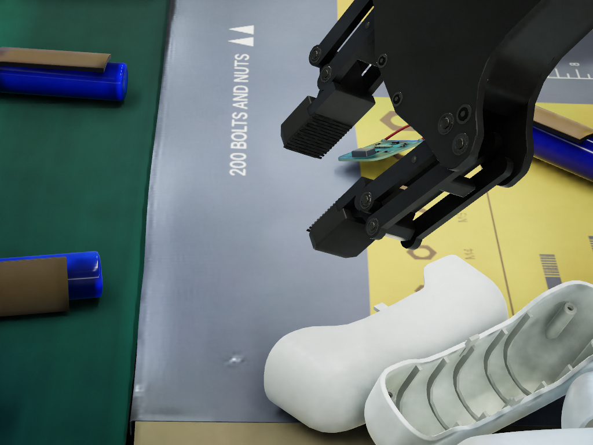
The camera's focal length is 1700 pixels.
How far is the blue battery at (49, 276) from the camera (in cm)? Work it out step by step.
True span ≈ 2.2 cm
Opposite edges: (48, 255), (52, 312)
Apparent span = √((52 − 48)² + (312 − 255)²) = 57 px
Distance = focal length × true span ÷ apparent span = 1700 × 2.2 ÷ 57 = 65.6 cm
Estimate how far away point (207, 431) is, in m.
0.571
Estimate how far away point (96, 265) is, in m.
0.639
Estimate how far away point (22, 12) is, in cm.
87.3
